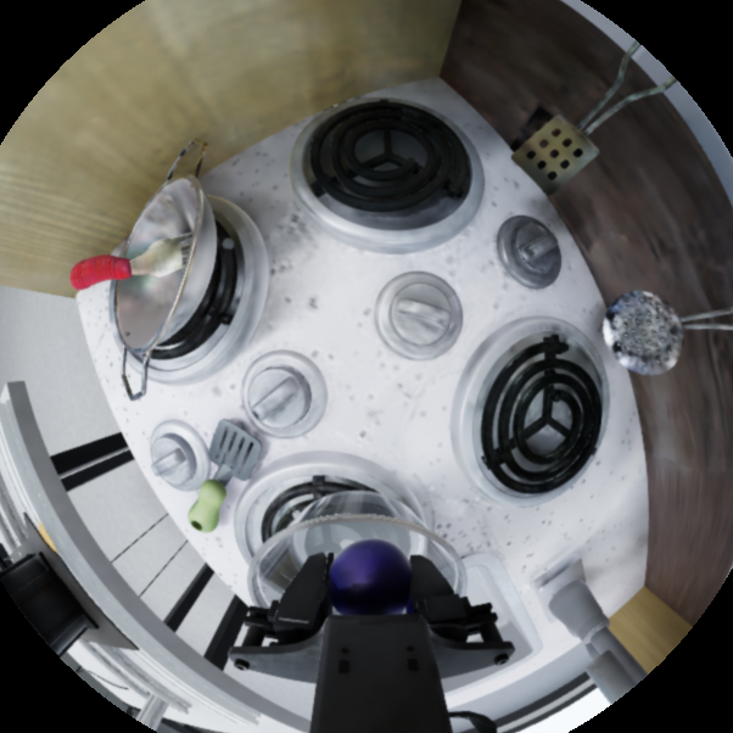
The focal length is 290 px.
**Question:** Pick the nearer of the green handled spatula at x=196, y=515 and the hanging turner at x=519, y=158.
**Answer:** The hanging turner.

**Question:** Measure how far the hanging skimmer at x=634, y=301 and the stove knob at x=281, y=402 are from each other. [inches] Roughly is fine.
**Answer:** 8 inches.

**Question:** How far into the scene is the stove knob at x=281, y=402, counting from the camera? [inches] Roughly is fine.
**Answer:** 6 inches.

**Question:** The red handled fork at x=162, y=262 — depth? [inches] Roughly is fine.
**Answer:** 5 inches.

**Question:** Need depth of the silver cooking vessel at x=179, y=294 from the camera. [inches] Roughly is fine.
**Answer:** 4 inches.

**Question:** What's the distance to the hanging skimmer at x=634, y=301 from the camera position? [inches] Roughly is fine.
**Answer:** 4 inches.

